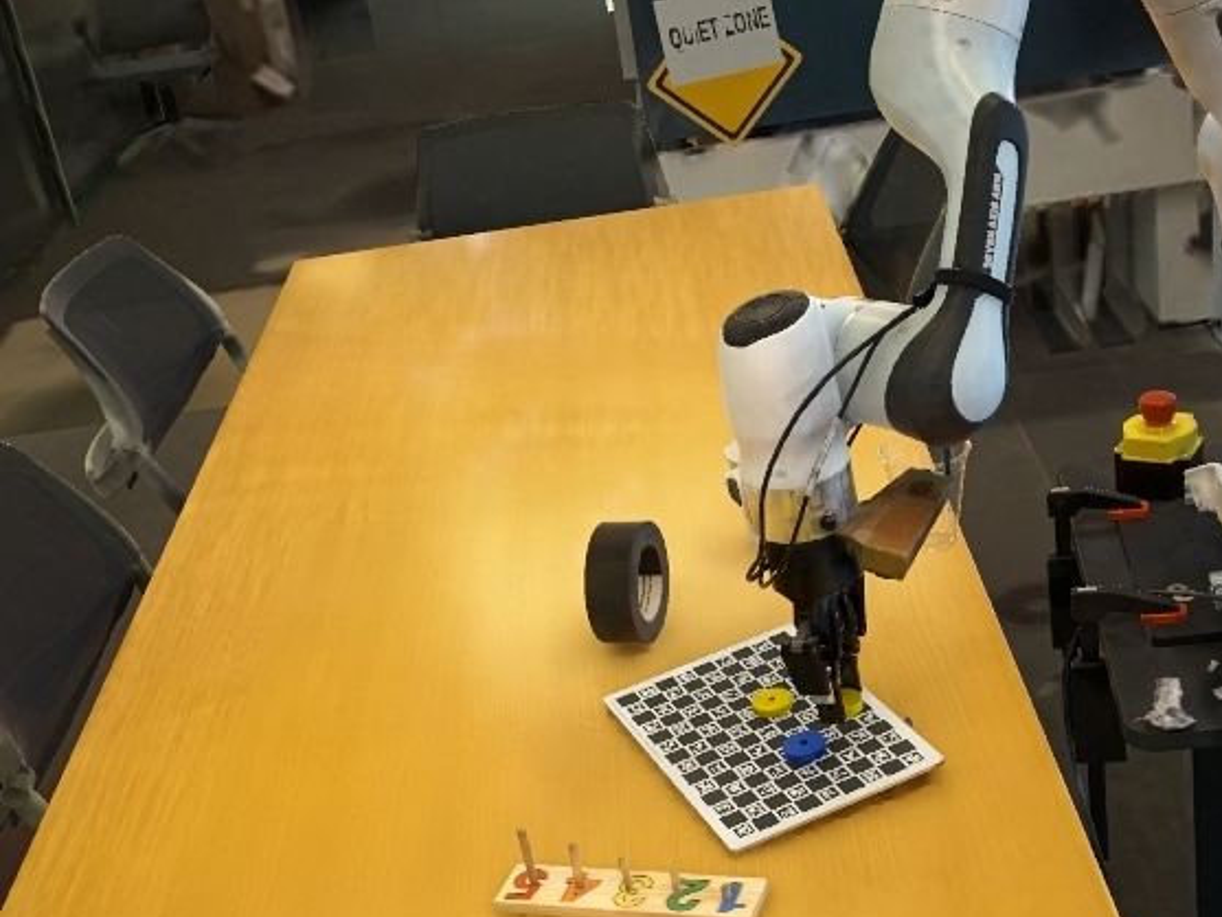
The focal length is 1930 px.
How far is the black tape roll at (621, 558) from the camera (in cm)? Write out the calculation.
Real span ~ 12.2 cm
Edge pixels: (626, 519), (626, 644)
Span in the image = 644 - 519 = 125 px
Distance from the camera = focal length * real span / span in the image = 1930 * 12.2 / 125 = 188.4 cm
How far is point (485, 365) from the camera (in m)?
2.721
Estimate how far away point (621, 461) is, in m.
2.344
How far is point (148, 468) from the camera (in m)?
2.670
